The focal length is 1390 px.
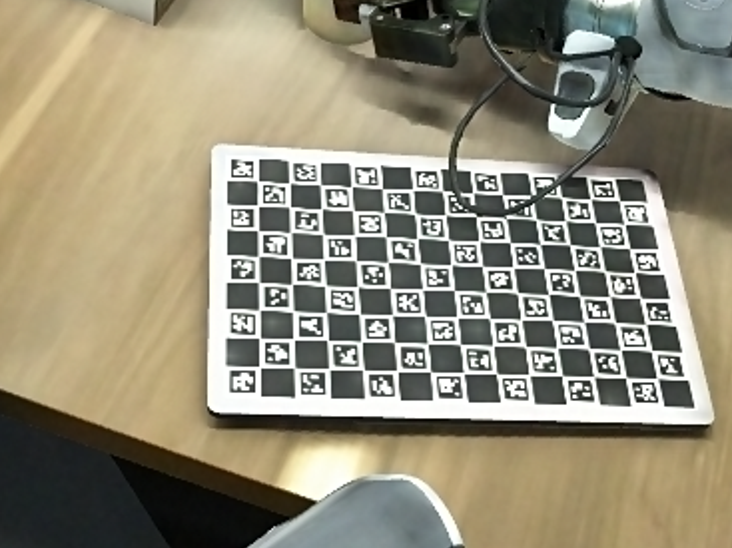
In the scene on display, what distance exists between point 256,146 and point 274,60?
0.08 metres

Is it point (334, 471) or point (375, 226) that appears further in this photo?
point (375, 226)

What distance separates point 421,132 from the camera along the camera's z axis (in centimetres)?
95.5

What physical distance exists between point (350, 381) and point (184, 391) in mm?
96

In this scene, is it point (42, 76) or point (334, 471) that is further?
point (42, 76)

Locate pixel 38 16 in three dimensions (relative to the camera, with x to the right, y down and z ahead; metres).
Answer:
(-0.228, -0.180, 0.974)

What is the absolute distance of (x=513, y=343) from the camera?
833mm

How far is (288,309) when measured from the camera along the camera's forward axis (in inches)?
32.46

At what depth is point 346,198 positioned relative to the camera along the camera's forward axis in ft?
2.90

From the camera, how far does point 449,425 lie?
2.664ft

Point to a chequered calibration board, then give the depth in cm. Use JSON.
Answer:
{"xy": [405, 327], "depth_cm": 82.9}

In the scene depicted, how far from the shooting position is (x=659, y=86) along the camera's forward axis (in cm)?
86.4

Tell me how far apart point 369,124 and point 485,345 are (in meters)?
0.20

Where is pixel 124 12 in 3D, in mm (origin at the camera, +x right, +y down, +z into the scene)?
(-170, -185, 984)

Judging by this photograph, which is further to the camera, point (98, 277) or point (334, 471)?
point (98, 277)

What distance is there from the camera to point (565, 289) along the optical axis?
2.835 ft

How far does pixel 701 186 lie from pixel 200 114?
0.35m

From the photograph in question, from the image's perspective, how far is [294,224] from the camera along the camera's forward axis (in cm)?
86.4
